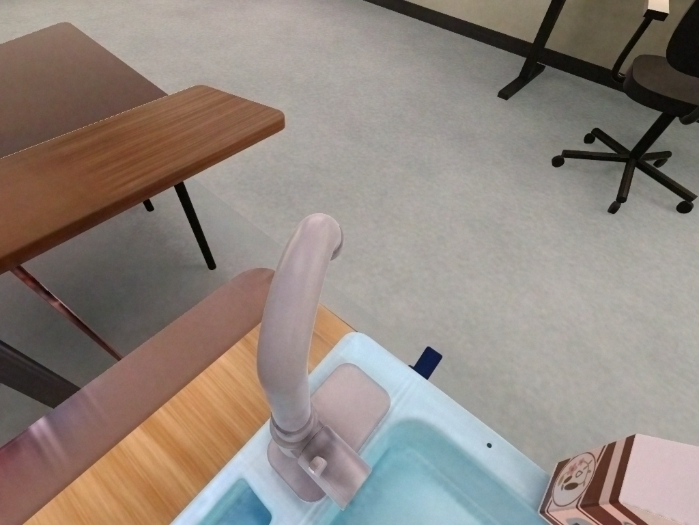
> how far away is the gray toy faucet knob @ (333, 472) from the camera in this shot
In mm, please.
180
> Depth to the spot at pixel (344, 513), please. In mm, please.
254
> Is the separation between the spot at pixel (697, 93) and the camera under 800 mm? (yes/no)
No
